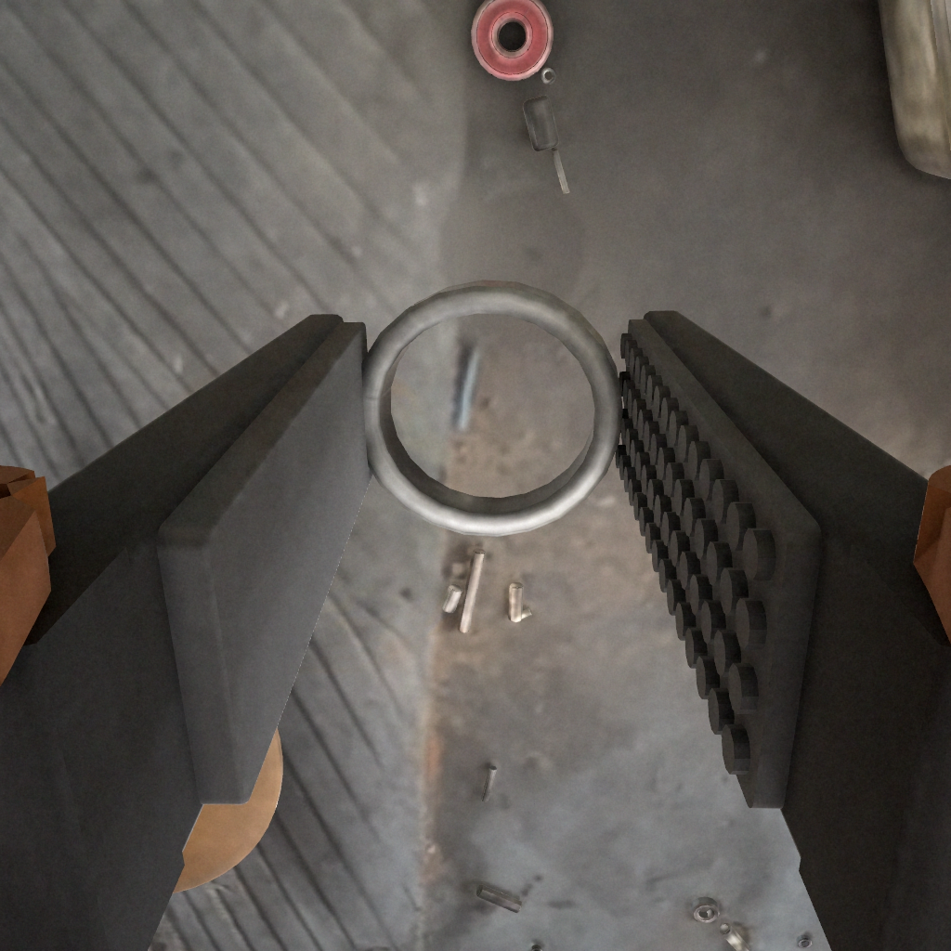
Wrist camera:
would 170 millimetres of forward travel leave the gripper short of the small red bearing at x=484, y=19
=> no
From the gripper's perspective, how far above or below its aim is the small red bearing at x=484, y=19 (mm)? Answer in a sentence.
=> Shift 57 millimetres up to line up.
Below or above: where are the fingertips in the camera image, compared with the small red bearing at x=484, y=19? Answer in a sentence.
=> In the camera image, the fingertips are below the small red bearing at x=484, y=19.
